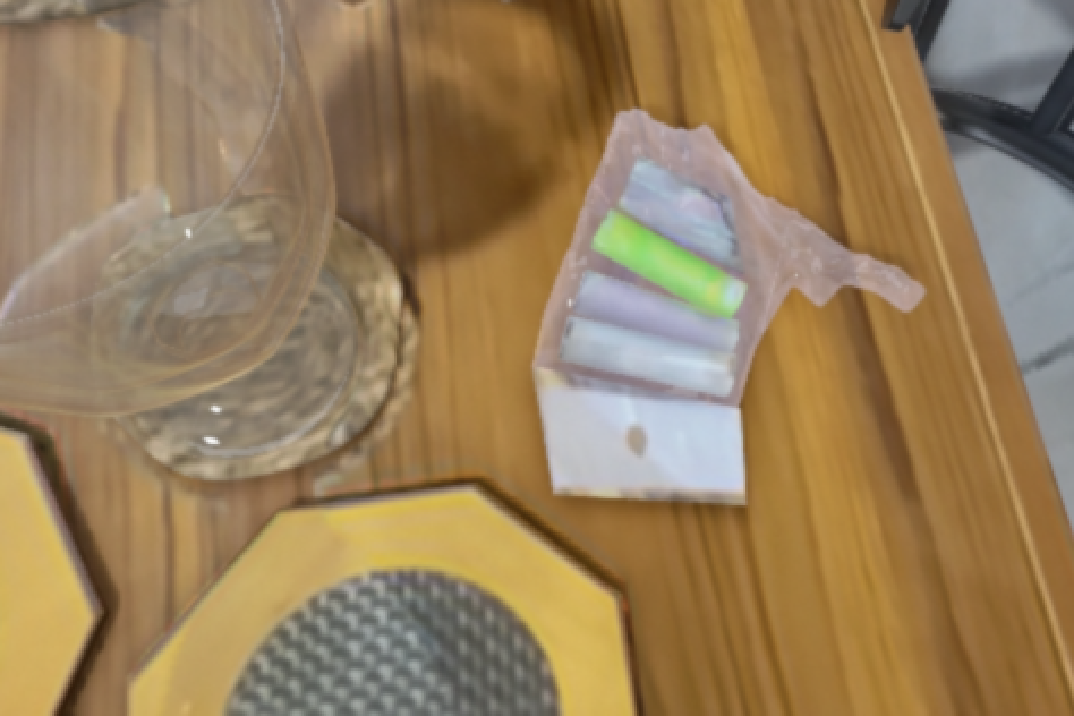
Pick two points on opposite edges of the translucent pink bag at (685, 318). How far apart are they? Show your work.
Real span ≈ 13.2 cm
Opposite edges: (557, 493), (774, 199)
Apparent span = √((774 - 557)² + (493 - 199)²) = 365 px
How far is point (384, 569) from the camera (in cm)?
25.1
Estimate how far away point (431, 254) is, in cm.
29.1
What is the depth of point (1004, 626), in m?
0.289
